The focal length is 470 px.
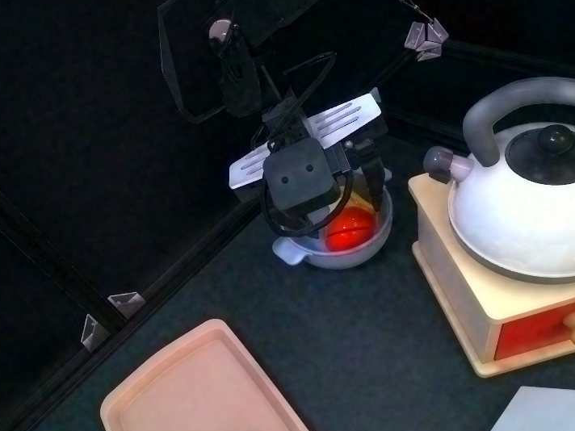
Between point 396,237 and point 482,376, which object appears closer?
point 482,376

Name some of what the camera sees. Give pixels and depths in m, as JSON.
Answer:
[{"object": "white kettle", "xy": [539, 217], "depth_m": 0.307}, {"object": "kettle lid", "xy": [558, 146], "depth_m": 0.306}]

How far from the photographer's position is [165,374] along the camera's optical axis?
18.53 inches

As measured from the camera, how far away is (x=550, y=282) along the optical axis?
0.33m

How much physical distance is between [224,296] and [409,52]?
47.0 cm

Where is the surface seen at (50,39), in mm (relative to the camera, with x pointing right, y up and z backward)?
(-182, 135, -356)

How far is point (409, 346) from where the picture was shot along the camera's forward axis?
43.9cm

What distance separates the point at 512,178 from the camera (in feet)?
1.05

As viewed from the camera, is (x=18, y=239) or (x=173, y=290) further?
(x=173, y=290)

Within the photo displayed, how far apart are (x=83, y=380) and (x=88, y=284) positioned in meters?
0.12

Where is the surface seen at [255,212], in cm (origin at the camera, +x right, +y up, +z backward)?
(-4.0, 0.3, -58.7)

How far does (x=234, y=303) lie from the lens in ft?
1.68

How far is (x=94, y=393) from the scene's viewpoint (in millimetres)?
477

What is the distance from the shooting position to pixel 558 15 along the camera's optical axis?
62.5 centimetres

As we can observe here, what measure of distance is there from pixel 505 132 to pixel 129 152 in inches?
12.87

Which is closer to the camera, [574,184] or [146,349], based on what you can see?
[574,184]

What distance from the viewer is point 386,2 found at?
25.57 inches

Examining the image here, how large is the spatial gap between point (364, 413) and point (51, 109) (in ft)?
1.21
